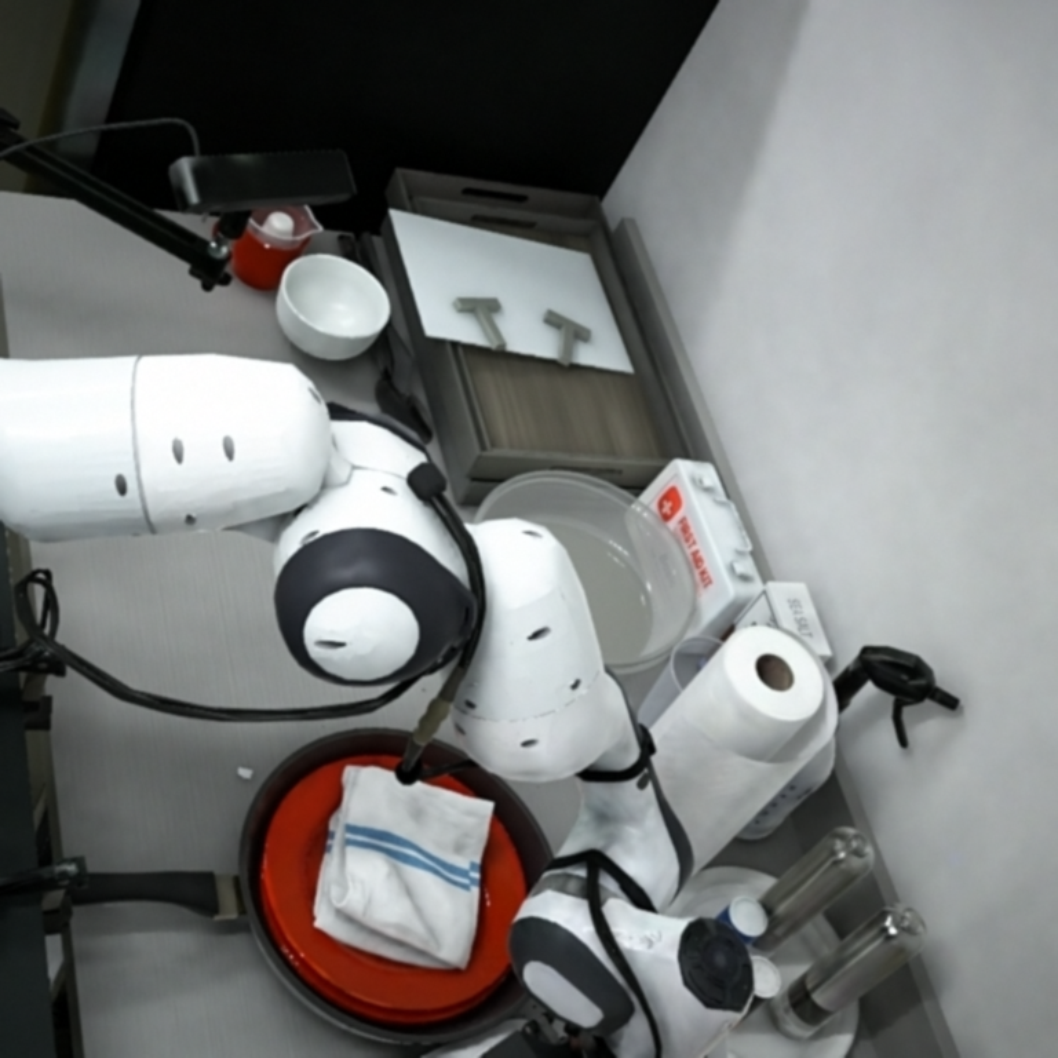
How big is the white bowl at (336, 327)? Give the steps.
Physical size ≈ 12.8 cm
Edges: (278, 294), (387, 321)
Size in pixels = √((387 - 278)² + (321 - 294)²) = 112 px
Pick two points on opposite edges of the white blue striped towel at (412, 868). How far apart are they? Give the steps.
Physical size ≈ 14.7 cm
Edges: (325, 852), (479, 882)
Size in pixels = √((479 - 325)² + (882 - 852)²) = 157 px
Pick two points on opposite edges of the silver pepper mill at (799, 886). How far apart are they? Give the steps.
Physical size ≈ 4.9 cm
Edges: (786, 872), (822, 911)
Size in pixels = √((822 - 786)² + (911 - 872)²) = 53 px
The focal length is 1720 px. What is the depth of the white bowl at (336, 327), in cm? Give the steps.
Distance from the camera = focal length · physical size / size in pixels = 1720 · 12.8 / 112 = 196.6 cm
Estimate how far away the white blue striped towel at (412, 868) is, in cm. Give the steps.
Distance from the camera = focal length · physical size / size in pixels = 1720 · 14.7 / 157 = 161.0 cm
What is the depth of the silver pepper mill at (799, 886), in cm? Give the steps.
Distance from the camera = focal length · physical size / size in pixels = 1720 · 4.9 / 53 = 159.0 cm
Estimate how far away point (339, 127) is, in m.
2.11
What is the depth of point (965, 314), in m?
1.68
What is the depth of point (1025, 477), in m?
1.60
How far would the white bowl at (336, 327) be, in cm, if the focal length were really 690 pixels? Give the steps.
Distance from the camera = focal length · physical size / size in pixels = 690 · 12.8 / 112 = 78.9 cm
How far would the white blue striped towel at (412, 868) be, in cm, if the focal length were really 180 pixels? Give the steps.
Distance from the camera = focal length · physical size / size in pixels = 180 · 14.7 / 157 = 16.9 cm
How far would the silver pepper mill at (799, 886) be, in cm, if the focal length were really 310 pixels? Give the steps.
Distance from the camera = focal length · physical size / size in pixels = 310 · 4.9 / 53 = 28.7 cm
